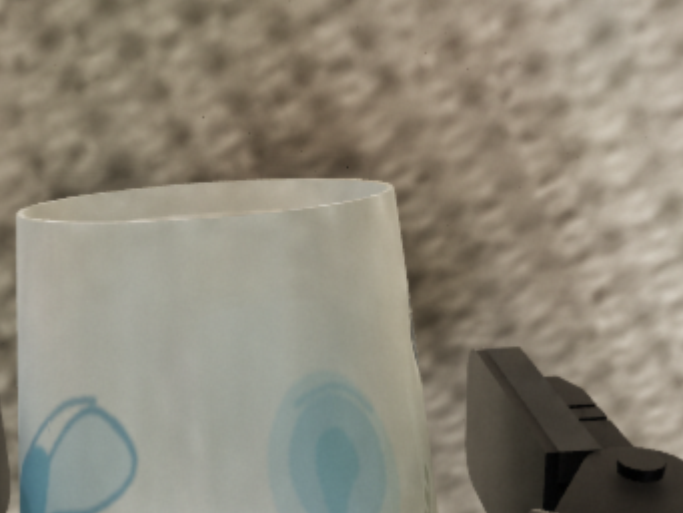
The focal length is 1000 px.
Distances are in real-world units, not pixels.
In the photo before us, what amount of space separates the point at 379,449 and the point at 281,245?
0.099 ft

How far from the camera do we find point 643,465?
0.11 metres

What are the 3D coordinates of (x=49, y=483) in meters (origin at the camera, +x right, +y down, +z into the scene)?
(-0.038, 0.030, 0.126)

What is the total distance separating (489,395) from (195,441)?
0.04 meters

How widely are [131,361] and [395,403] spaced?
3.6 cm

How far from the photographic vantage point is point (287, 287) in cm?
11.9

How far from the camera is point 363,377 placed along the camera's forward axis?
0.413 ft

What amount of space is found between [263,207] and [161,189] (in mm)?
17

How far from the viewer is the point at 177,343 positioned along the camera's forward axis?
11.7 centimetres

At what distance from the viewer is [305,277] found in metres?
0.12

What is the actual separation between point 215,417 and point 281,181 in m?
0.06

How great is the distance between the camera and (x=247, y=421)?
0.12 metres

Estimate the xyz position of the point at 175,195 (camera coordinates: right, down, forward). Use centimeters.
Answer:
(-2.8, -1.0, 16.6)

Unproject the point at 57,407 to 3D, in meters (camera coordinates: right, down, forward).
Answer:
(-0.036, 0.019, 0.123)

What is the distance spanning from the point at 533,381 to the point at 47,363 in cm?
6.5

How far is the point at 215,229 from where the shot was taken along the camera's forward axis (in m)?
0.12

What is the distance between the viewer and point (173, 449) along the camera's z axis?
11.7 centimetres

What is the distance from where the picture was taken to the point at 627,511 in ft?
0.34
